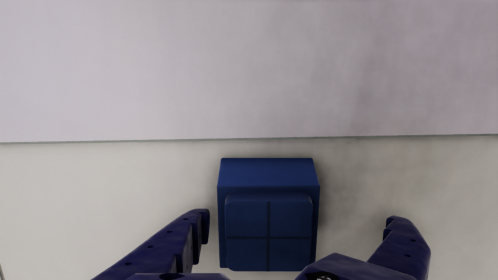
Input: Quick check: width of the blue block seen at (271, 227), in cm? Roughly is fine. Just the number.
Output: 3
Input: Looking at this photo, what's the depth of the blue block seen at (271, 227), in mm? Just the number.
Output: 136
